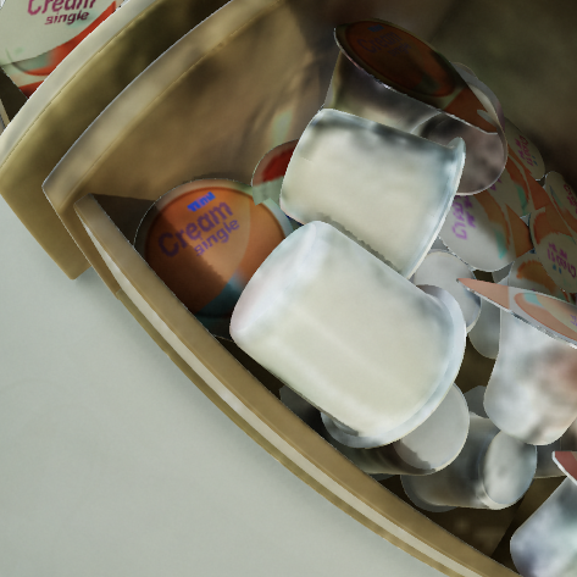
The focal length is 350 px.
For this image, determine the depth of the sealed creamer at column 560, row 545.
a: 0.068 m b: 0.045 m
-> b
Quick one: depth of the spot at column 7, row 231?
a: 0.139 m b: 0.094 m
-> b
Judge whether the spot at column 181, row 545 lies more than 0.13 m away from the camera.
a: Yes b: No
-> b
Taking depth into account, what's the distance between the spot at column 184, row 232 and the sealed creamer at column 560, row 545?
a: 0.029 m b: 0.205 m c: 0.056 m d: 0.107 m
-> d
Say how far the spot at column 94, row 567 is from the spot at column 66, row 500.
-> 0.022 m
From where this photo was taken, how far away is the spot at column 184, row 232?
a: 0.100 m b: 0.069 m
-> b
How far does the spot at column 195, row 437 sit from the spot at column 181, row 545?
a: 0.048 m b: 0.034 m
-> b
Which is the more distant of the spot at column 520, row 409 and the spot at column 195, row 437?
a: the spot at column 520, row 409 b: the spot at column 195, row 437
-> b
